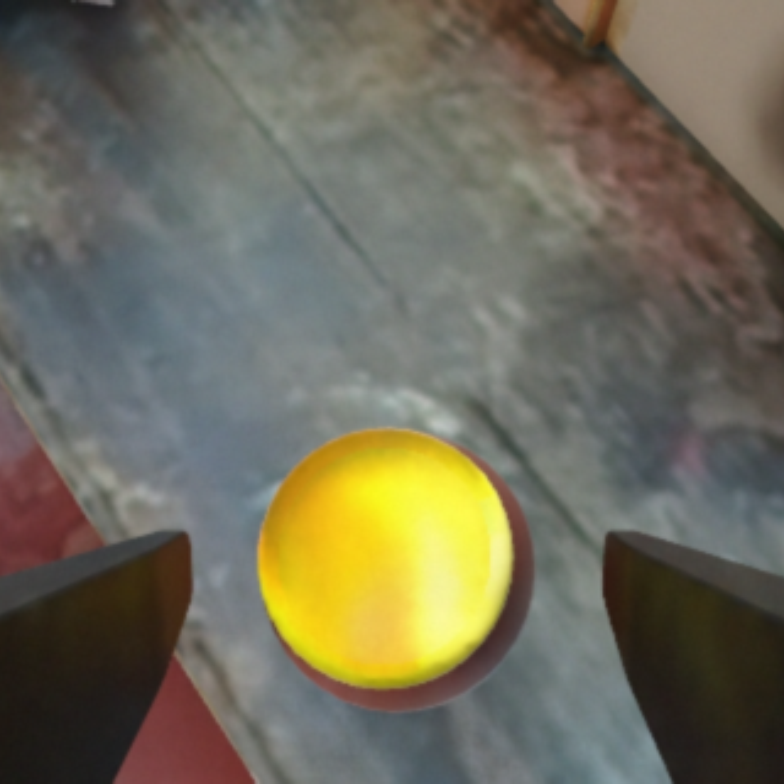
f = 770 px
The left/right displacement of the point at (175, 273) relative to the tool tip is 8.1 cm left.
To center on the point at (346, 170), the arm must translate left.
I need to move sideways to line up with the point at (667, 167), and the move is 9.4 cm right.
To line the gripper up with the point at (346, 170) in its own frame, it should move 2.2 cm left and 7.5 cm up.
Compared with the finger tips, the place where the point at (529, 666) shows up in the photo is lower.
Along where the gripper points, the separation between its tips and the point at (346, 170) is 18.0 cm.
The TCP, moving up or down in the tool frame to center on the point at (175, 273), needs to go 3.8 cm up.
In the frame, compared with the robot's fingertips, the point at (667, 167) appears higher.
